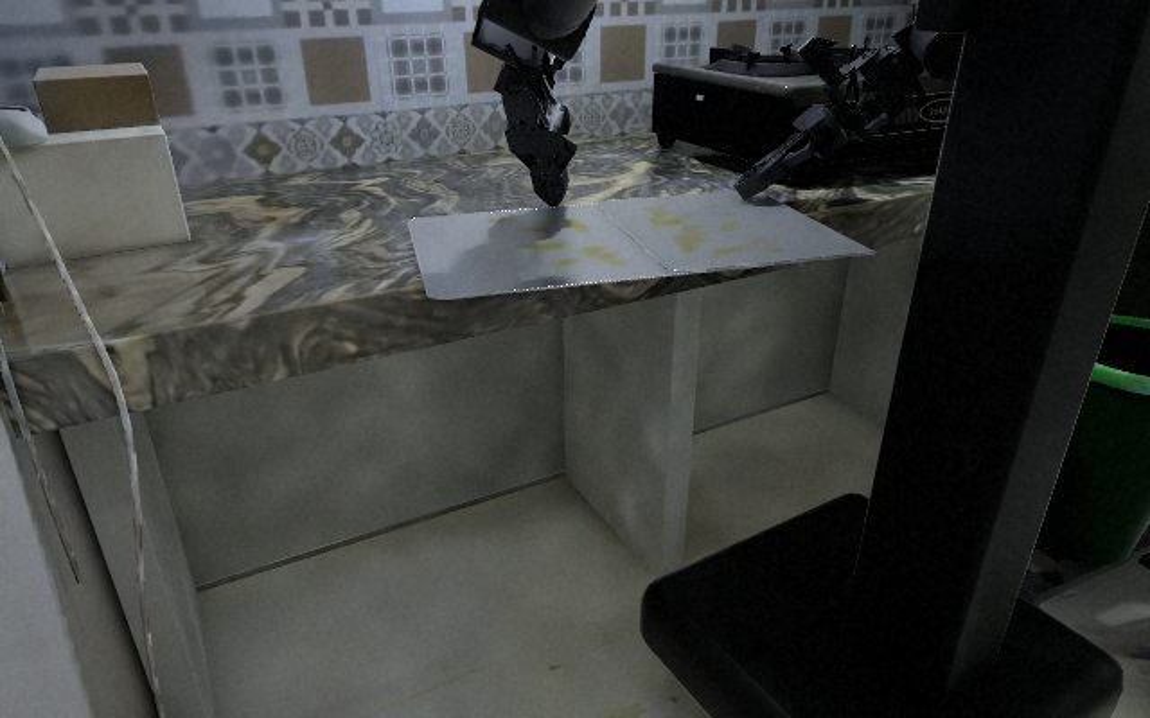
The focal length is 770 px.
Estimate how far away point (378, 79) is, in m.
1.424
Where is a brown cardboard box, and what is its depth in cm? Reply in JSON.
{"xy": [117, 87], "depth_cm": 101.6}
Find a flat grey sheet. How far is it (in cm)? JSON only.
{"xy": [775, 239], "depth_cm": 104.2}
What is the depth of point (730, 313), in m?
2.122
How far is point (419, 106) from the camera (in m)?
1.479
